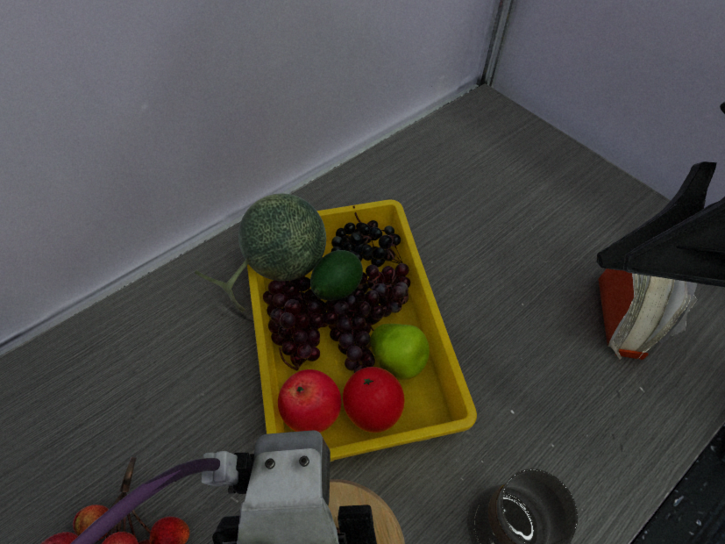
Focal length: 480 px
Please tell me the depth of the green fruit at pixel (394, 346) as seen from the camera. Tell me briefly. The z-distance from the camera to the green fruit at pixel (394, 346) is 614 millimeters.
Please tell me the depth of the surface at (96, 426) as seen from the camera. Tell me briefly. The z-distance from the camera to the surface at (96, 426) is 619 millimeters.
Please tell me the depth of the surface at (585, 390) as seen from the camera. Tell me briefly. The z-distance from the camera to the surface at (585, 390) is 657 millimeters.
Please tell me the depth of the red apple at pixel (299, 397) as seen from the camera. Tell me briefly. The z-distance from the camera to the red apple at pixel (299, 397) is 567 millimeters.
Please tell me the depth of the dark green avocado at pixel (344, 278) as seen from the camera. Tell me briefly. The z-distance from the camera to the dark green avocado at pixel (344, 278) is 651 millimeters.
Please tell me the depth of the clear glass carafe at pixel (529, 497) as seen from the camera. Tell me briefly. The z-distance from the camera to the clear glass carafe at pixel (529, 497) is 557 millimeters.
